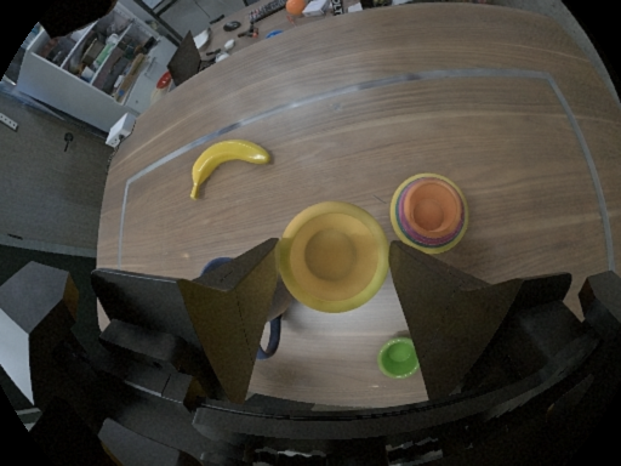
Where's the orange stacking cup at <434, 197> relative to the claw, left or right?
right

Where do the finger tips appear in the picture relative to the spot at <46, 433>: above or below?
above

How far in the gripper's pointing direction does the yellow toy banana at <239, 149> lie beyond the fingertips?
about 10.7 inches

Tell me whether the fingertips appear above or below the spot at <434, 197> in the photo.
below

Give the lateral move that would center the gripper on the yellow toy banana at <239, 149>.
5.1 inches to the left

